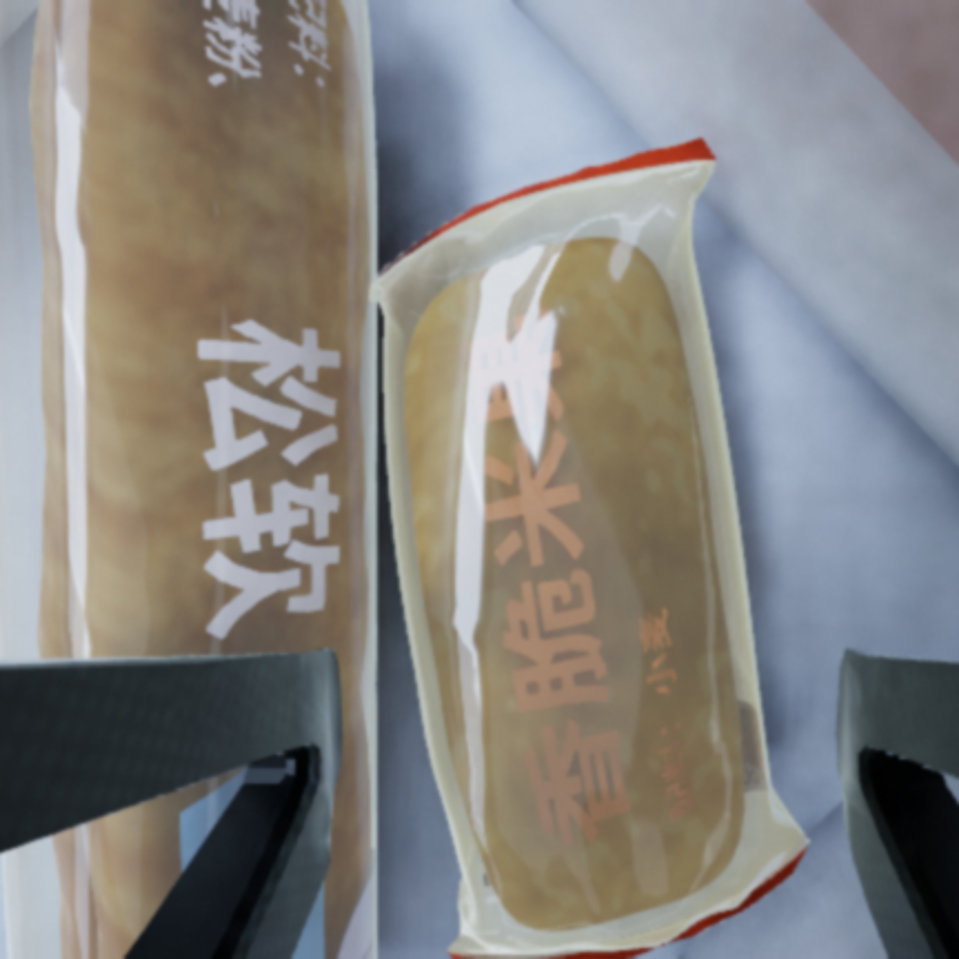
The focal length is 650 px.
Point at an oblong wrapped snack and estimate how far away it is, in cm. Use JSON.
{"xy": [584, 342], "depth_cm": 7.9}
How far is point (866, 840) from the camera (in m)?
0.063
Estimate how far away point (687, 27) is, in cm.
7.4
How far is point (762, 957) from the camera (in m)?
0.100
